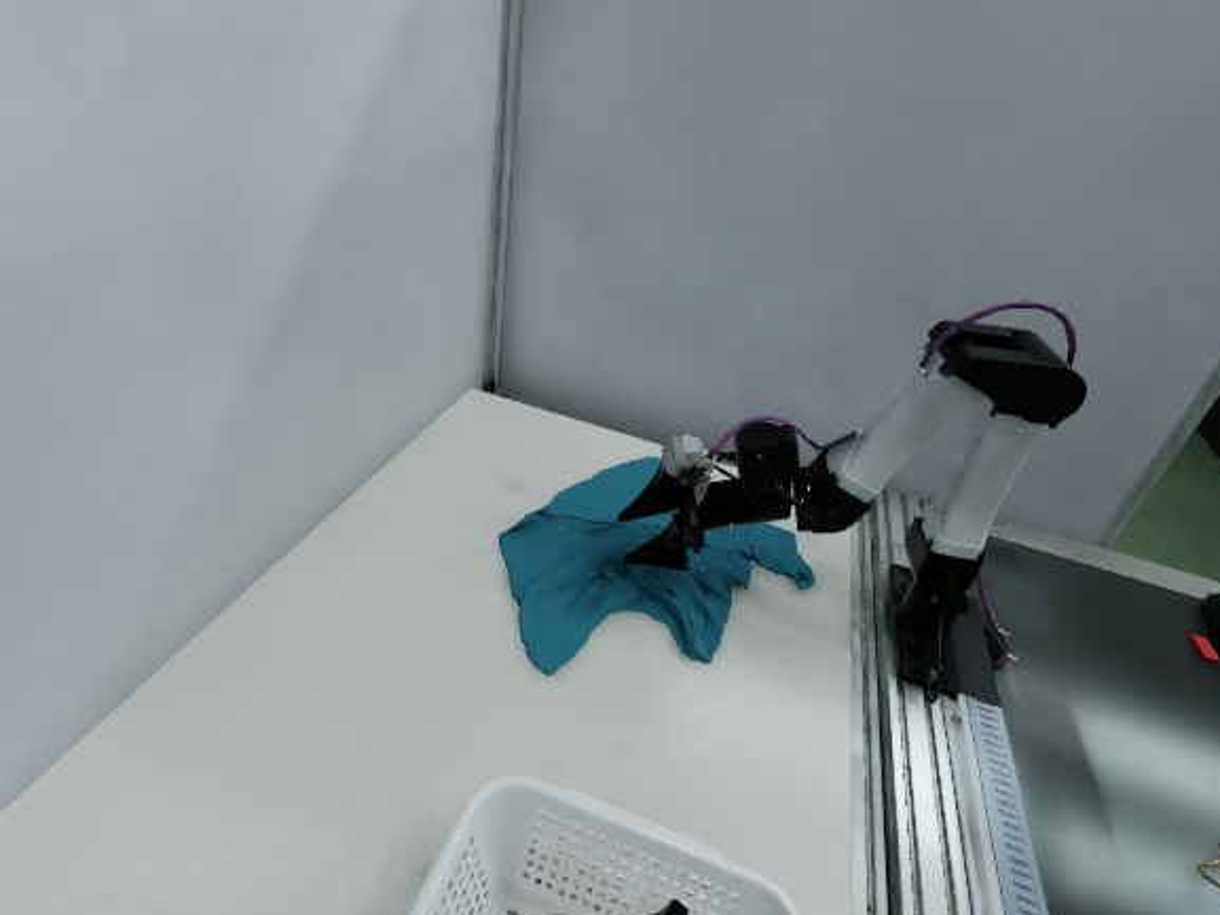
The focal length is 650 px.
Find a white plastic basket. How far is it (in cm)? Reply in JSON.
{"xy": [508, 816], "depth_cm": 52.0}
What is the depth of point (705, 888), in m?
0.489
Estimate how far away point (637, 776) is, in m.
0.642
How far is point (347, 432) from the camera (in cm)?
87.2
